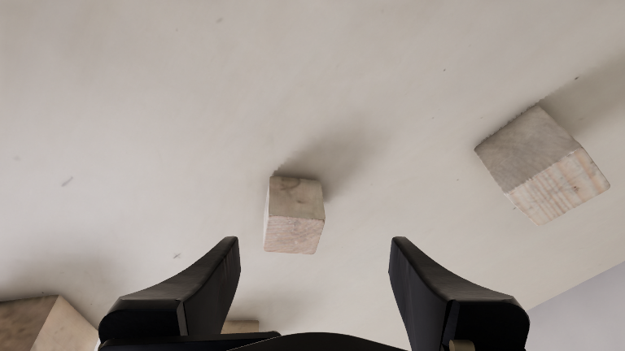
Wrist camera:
Which lies at a shorter distance from the camera: the wooden cube at column 306, row 212 or the spot at column 185, row 258? Tell me briefly.
Answer:
The wooden cube at column 306, row 212, I think.
Of the two, the spot at column 369, row 336 and the spot at column 57, row 127, which one is farther back? Tell me briefly.
Answer:
Probably the spot at column 369, row 336.
Using depth, how far is the wooden cube at column 306, row 212 from the spot at column 312, row 20 (mm)? Answer in a sentence.
Answer:
That's roughly 118 mm.
For this image, determine the depth of the spot at column 312, row 20. Report lengths in mm. Tell me briefly.
Answer:
196 mm.
How far back from the lens is the spot at column 272, row 41 (mm)? Tell me briefly.
Answer:
Roughly 201 mm.
Please determine how far apart the spot at column 398, row 98 and the spot at column 359, row 71 are. Report lengths in mm. Answer in a sentence.
Answer:
I'd say 33 mm.
How far does the camera sit from the spot at column 359, row 71 (mm)? Tell me briefly.
Answer:
Looks like 217 mm.
Report the depth value at the spot at column 398, row 98. Report lengths in mm. Answer in a sentence.
Answer:
The camera is 231 mm from the spot at column 398, row 98.
